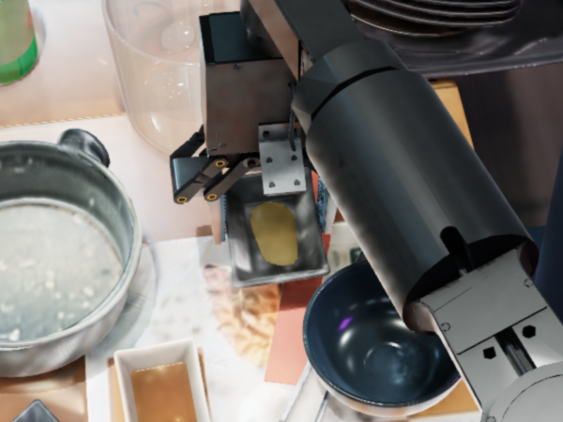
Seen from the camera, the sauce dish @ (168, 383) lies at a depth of 1.15 metres.
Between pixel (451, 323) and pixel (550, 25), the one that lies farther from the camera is pixel (550, 25).
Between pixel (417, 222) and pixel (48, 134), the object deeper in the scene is pixel (48, 134).
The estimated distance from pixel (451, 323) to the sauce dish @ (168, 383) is 0.47 metres.
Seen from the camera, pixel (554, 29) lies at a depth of 1.35 metres.
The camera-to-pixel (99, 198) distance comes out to 1.21 metres.
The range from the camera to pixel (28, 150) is 1.21 metres.
